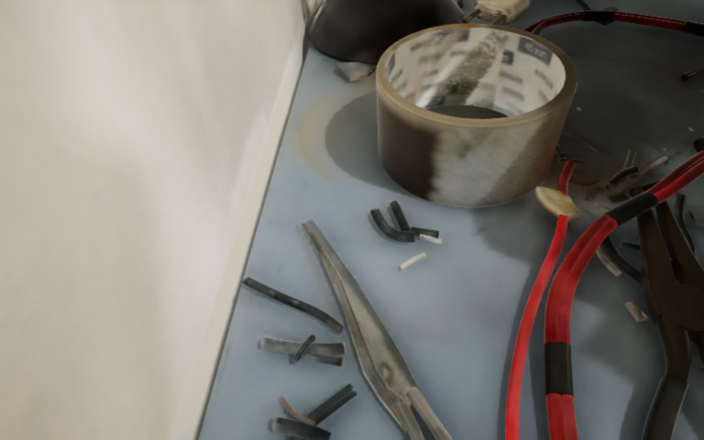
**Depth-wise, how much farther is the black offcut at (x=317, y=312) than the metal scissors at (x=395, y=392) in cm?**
2.4 cm

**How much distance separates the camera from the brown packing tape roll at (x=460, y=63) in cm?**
23.9 cm

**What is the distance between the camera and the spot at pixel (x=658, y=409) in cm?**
13.5 cm

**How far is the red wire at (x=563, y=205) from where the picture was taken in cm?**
18.7 cm

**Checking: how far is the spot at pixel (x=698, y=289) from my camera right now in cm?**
15.7 cm

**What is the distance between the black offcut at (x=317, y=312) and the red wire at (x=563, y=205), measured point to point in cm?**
10.9 cm

